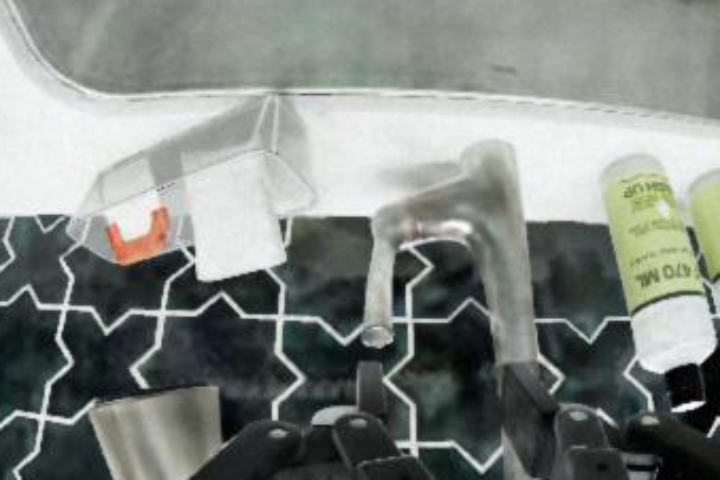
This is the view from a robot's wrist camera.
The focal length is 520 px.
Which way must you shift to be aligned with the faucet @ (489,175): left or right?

The faucet @ (489,175)? right.

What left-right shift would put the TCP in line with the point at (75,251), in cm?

Looks like 30.6 centimeters to the left.

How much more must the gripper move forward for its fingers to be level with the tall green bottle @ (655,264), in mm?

175 millimeters more.

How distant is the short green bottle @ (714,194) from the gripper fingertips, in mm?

That's about 378 millimeters.

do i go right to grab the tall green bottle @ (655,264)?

Yes.

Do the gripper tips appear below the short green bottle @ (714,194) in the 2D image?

Yes.

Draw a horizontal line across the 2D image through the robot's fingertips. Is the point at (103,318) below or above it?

In the 2D image, the point at (103,318) is above the robot's fingertips.

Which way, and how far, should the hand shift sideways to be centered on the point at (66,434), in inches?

Estimate: 10.8 inches to the left.

